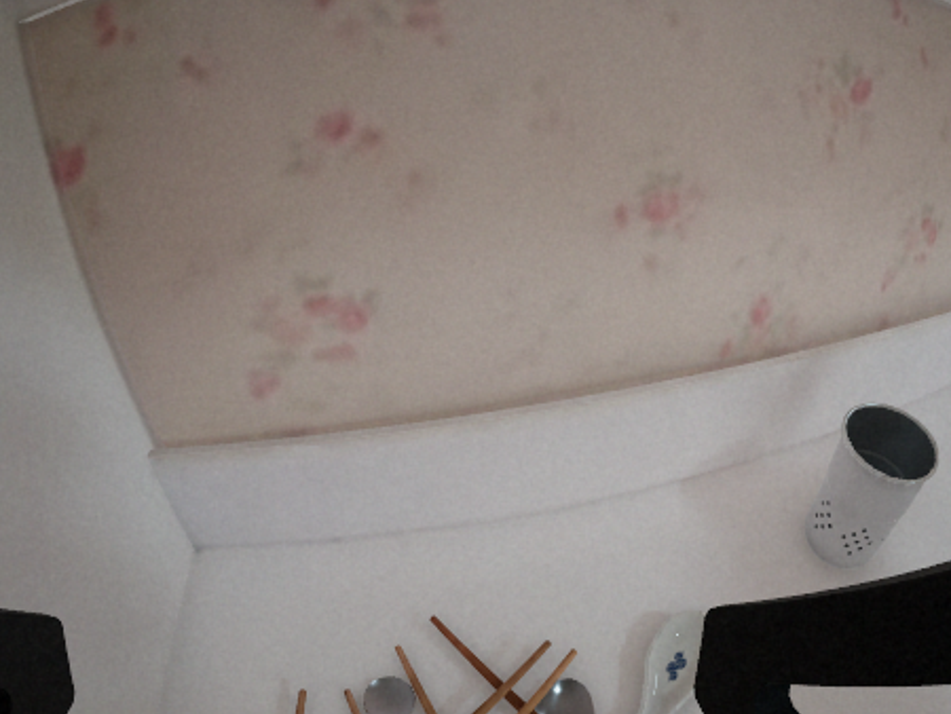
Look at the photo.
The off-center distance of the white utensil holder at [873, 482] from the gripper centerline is 304 mm to the right.
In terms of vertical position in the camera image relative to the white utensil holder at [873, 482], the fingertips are further down.
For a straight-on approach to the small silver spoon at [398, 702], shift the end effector 0 mm to the right and 156 mm down.
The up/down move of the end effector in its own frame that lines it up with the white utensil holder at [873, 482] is 31 mm down.
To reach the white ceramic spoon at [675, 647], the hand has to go right.
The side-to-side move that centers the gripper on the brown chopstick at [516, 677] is 69 mm to the right.
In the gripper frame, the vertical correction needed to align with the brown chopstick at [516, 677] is 129 mm down.
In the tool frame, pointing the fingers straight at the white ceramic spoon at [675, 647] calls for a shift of 176 mm to the right and 130 mm down.
